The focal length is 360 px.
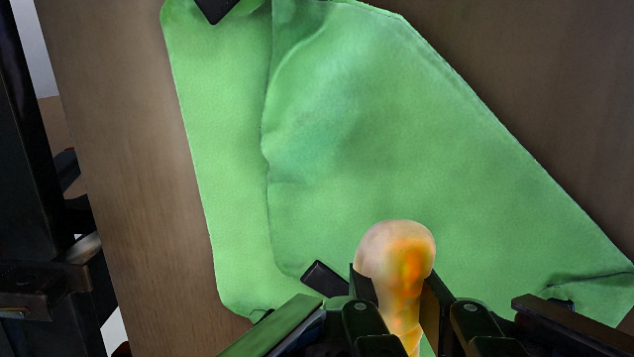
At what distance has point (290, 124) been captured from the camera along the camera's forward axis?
0.539 ft

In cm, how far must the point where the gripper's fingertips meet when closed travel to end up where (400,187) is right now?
5.4

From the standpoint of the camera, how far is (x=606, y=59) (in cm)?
17.2

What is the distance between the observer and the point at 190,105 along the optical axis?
7.40 inches

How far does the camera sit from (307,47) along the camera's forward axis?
0.164 metres

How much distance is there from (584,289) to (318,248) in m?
0.153

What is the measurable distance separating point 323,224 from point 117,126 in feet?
0.411

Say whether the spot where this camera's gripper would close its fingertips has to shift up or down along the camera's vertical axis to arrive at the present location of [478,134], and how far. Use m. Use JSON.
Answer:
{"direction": "up", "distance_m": 0.069}

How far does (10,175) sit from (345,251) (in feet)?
0.626

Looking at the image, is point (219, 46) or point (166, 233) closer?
point (219, 46)

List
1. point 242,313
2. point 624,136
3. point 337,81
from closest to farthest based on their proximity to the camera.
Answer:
1. point 337,81
2. point 624,136
3. point 242,313

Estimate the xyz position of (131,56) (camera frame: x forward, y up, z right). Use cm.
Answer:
(18.3, 6.2, -9.4)

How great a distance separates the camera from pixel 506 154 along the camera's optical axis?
18.4 centimetres

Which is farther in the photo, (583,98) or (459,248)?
(459,248)

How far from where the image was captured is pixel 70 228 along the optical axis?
0.229 meters

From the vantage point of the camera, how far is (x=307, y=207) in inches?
8.04

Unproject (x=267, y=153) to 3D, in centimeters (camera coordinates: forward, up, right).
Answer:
(17.4, 1.2, -2.3)

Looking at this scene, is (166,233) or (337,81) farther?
(166,233)

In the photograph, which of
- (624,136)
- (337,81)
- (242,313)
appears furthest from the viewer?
(242,313)

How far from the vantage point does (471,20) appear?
16.9 cm

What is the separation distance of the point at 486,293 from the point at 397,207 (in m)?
0.080

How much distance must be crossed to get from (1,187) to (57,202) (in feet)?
0.090

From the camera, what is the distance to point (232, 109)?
0.616 ft

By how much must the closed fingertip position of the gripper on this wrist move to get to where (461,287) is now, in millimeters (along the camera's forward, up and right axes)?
(53, -18, 54)

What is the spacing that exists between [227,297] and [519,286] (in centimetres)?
17.9

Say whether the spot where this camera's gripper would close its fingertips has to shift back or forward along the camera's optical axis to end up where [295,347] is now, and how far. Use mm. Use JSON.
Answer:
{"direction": "back", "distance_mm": 62}

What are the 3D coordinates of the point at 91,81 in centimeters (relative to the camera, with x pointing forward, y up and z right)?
(18.9, 5.0, -11.7)
